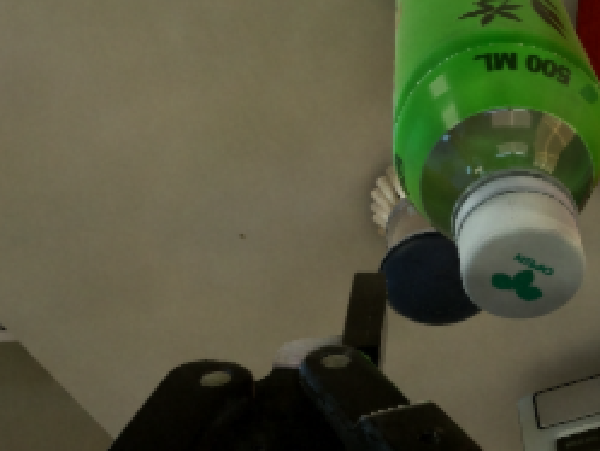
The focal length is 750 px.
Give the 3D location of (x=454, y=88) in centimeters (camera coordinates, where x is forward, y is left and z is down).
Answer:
(20.0, -4.2, -3.7)

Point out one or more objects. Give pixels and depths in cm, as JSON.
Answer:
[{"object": "white bottle cap", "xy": [519, 244], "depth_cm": 16.8}, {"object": "green bottle", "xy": [500, 59], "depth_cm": 19.8}]

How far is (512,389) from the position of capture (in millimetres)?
498

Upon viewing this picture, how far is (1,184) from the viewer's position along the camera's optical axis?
0.442 meters

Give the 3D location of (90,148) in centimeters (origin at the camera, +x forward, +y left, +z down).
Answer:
(42.0, 11.0, -4.1)

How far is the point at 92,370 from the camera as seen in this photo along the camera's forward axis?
0.529 m

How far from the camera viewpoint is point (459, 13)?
0.226 metres

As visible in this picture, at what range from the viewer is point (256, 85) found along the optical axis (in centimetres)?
38.5

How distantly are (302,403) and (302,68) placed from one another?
277mm

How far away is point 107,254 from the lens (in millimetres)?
464

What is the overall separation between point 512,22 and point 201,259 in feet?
0.931

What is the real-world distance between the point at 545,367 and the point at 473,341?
0.055 m

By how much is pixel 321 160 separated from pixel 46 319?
0.219 meters

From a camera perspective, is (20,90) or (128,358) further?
(128,358)

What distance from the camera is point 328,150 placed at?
1.320 feet

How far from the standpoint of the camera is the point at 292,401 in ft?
0.394
